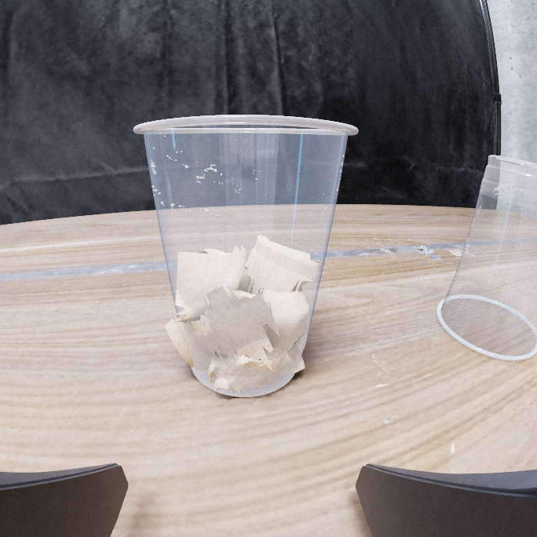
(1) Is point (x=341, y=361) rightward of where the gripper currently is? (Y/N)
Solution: Y
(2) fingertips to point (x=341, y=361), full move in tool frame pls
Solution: 2.3 inches to the right, 0.5 inches down, 3.5 inches forward
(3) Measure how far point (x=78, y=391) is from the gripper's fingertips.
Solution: 4.2 inches
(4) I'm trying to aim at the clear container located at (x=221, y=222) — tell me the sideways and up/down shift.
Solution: 0.3 inches to the left, 2.9 inches up
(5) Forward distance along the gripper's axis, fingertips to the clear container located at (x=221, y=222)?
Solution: 1.7 inches
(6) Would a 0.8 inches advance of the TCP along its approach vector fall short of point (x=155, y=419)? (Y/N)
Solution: Y
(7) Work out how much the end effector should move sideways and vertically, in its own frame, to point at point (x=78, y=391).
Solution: 3.4 inches to the left, 0.6 inches down
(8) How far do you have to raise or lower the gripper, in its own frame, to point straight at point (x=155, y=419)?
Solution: 0.7 inches down
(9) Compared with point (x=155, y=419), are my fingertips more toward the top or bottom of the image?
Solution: Bottom
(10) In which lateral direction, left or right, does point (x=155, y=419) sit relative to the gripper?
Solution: Left
